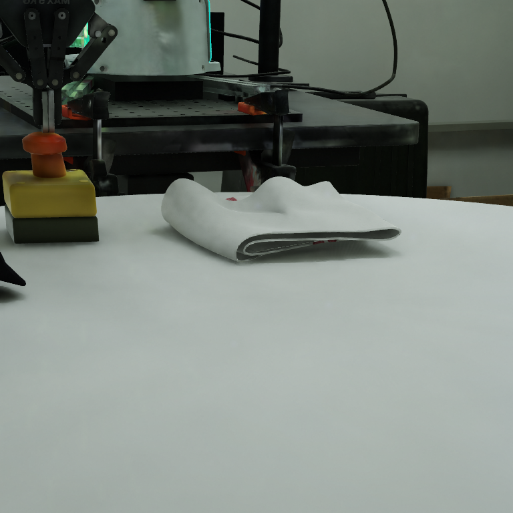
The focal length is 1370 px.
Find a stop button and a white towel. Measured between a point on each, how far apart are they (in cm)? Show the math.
Stop button: pixel (41, 206), depth ~ 116.5 cm
White towel: pixel (287, 222), depth ~ 116.6 cm
Gap across the image ~ 21.1 cm
Depth gap = 116.6 - 116.5 = 0.1 cm
Straight-line distance = sqrt(gap across the image**2 + depth gap**2) = sqrt(21.1**2 + 0.1**2) = 21.1 cm
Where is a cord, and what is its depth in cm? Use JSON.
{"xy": [286, 72], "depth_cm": 191.3}
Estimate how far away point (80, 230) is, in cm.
117.8
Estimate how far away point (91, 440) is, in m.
0.712
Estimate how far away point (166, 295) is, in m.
1.010
